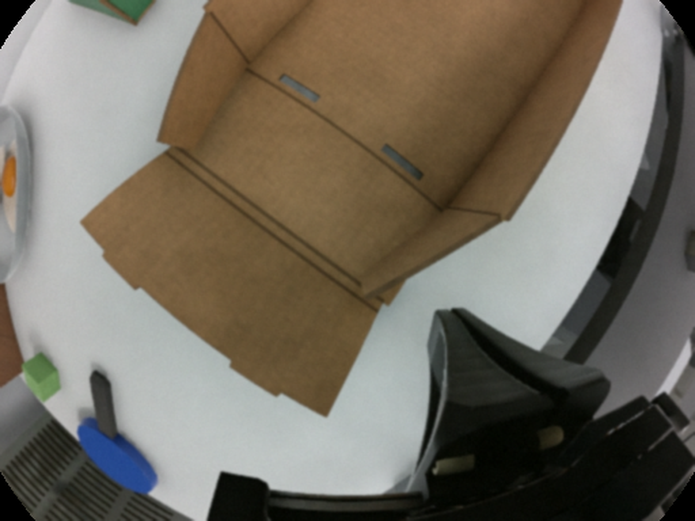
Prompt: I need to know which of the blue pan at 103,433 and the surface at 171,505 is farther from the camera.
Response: surface at 171,505

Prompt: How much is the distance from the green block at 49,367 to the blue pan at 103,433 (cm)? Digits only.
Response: 9.4

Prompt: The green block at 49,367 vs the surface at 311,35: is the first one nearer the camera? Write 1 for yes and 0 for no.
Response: 0

